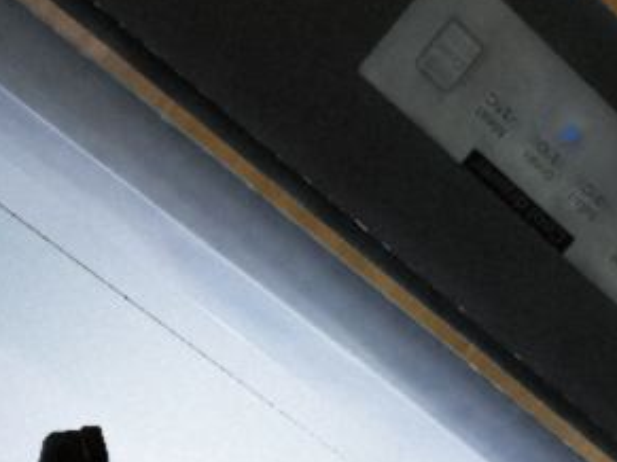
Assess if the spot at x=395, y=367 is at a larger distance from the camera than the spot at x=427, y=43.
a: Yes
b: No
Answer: a
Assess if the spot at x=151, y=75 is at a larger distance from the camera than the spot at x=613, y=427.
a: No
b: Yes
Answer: a
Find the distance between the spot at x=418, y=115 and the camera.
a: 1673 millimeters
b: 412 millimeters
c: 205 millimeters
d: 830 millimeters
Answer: b
